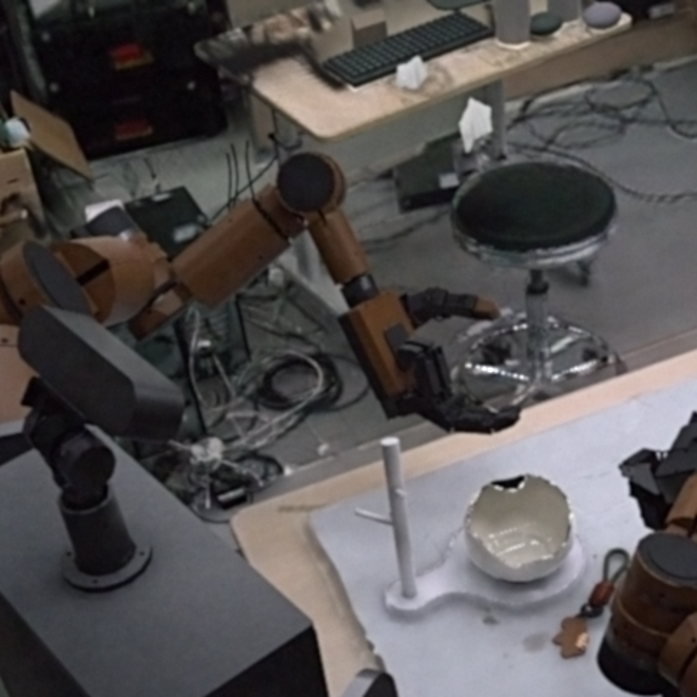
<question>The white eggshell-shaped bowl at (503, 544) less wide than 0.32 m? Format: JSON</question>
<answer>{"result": true}</answer>
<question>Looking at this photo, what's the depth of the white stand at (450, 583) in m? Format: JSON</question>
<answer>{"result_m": 1.61}</answer>
